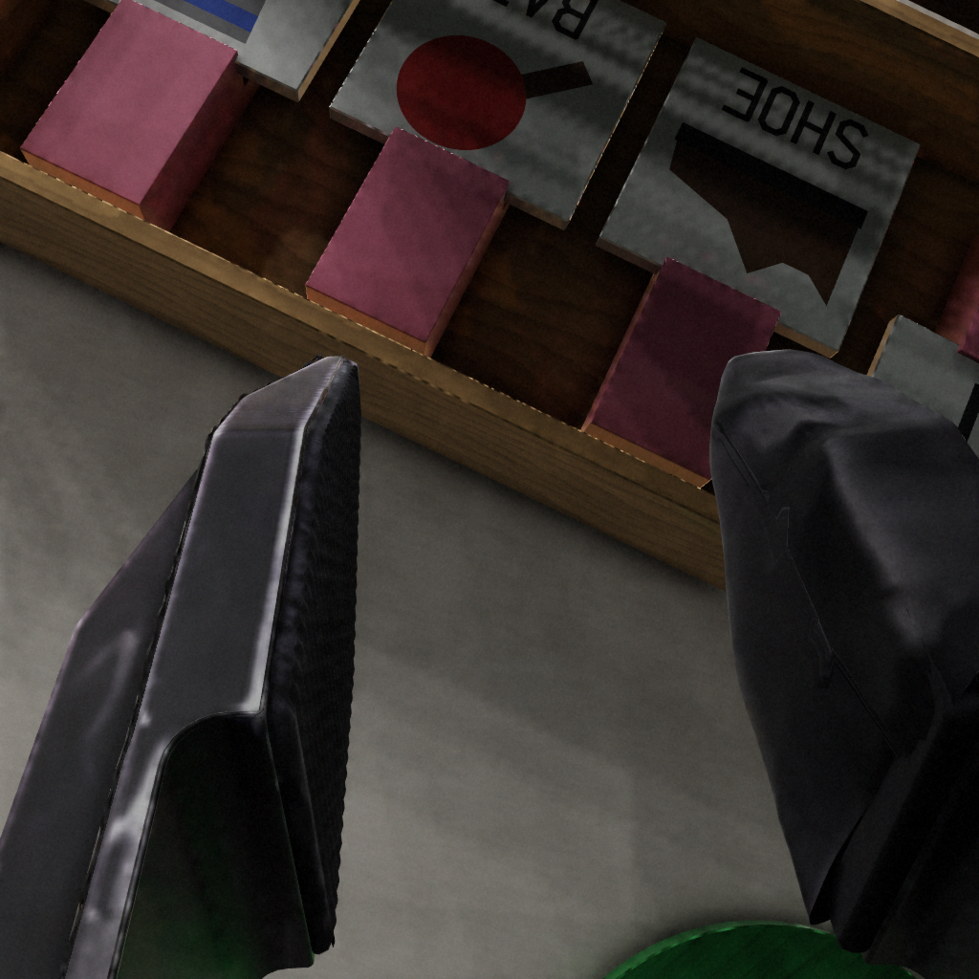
The distance from the fingertips to the shoe picture tile at pixel (734, 259) is 9.2 cm.
With the gripper as reference, the point at (646, 293) sits to the right.
Seen from the wrist camera, the point at (455, 42) is offset from the fingertips by 0.6 cm to the left.
Measured along the approach axis, the fingertips are short of the point at (646, 293) by 7.8 cm.
